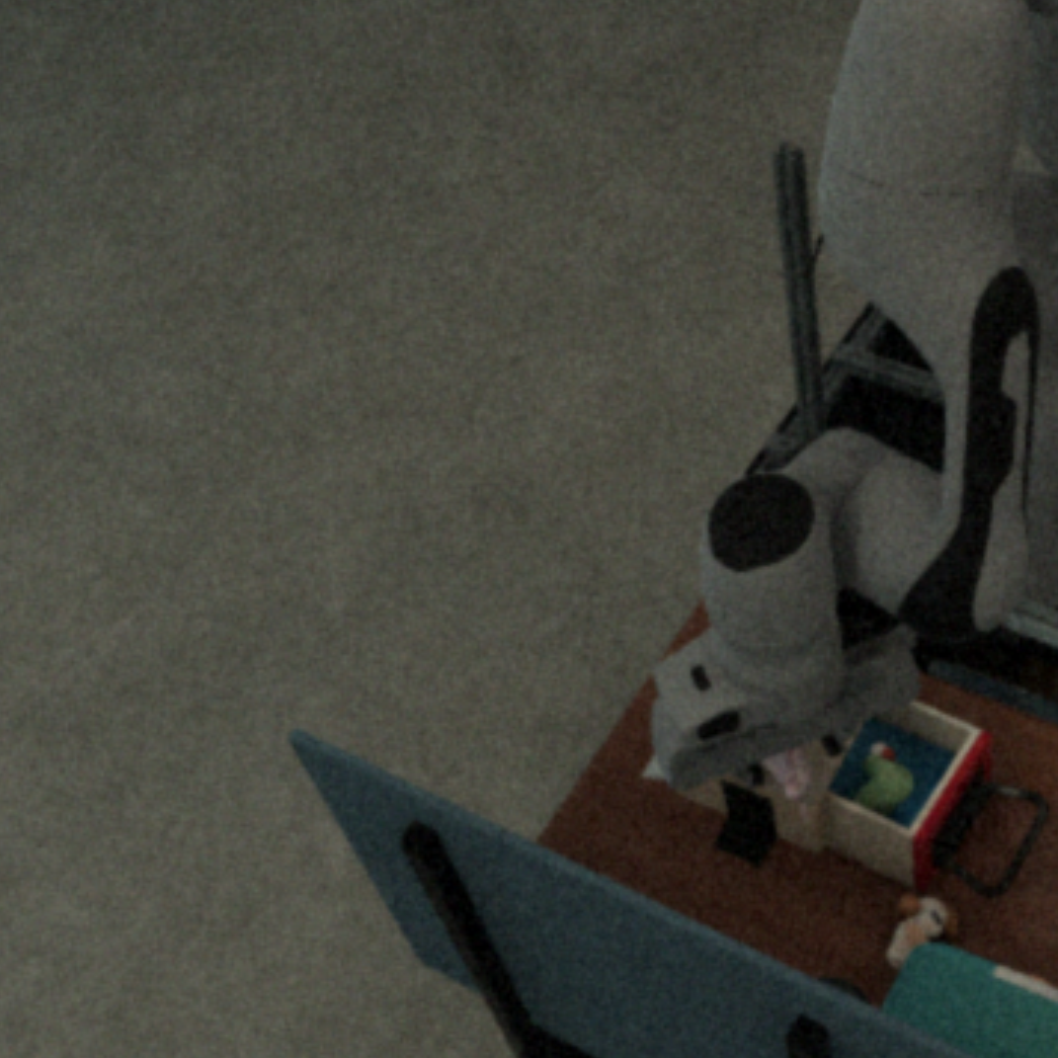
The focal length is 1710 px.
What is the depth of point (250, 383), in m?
2.790
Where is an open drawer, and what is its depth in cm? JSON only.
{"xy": [970, 780], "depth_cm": 134.1}
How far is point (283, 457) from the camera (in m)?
2.681
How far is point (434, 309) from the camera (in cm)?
282.2
